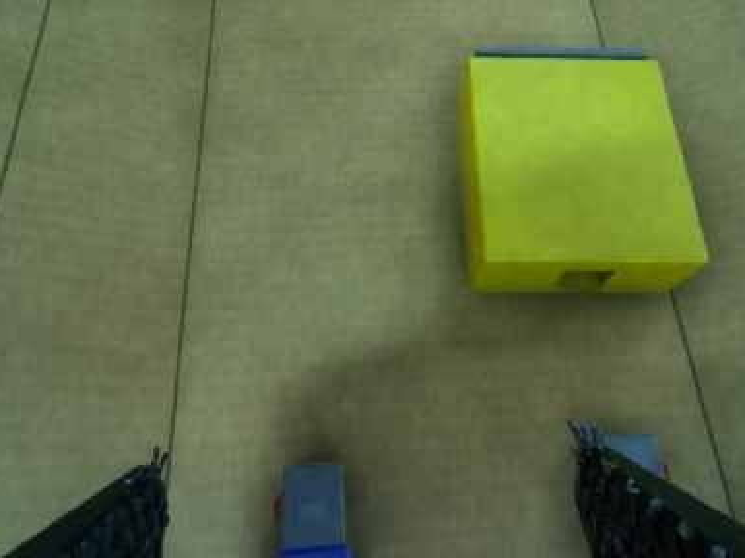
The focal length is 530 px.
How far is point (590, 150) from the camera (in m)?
0.15
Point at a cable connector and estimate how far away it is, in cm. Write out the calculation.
Location: (303, 485)
Edges: (273, 515), (344, 509)
Size in the image = sqrt((344 - 273)^2 + (515 - 509)^2) = 71 px
Physical size: about 1.7 cm
Depth = focal length * physical size / size in the image = 530 * 1.7 / 71 = 12.7 cm
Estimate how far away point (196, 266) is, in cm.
16.2
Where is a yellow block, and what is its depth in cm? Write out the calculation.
Location: (557, 152)
Edges: (462, 177), (684, 163)
Size in the image = sqrt((684 - 462)^2 + (177 - 163)^2) = 222 px
Physical size: about 6.4 cm
Depth = focal length * physical size / size in the image = 530 * 6.4 / 222 = 15.3 cm
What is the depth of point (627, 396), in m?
0.15
